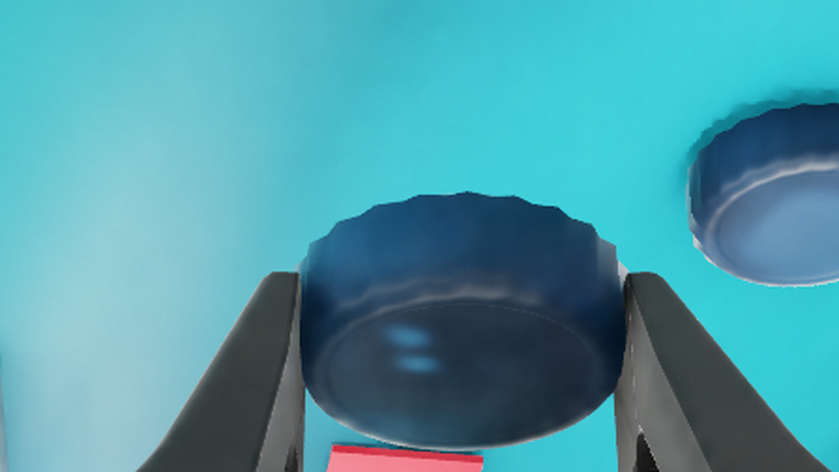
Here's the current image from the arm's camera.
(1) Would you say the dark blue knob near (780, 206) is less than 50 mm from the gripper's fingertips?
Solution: no
